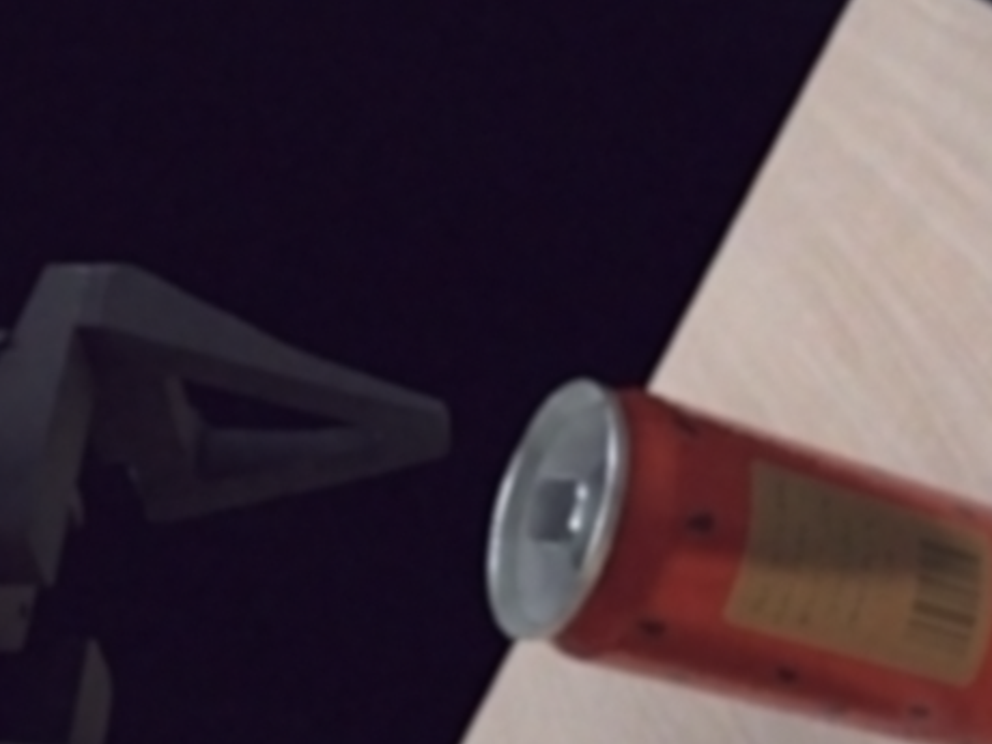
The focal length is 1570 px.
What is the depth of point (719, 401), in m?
0.580
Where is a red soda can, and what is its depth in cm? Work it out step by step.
Pixel: (792, 579)
Opposite edges: (812, 722), (877, 464)
Size in the image = sqrt((877 - 812)**2 + (722 - 464)**2) = 266 px
True size ~ 5.5 cm
Depth = focal length * true size / size in the image = 1570 * 5.5 / 266 = 32.5 cm
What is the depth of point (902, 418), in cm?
47.0
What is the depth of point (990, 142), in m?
0.469
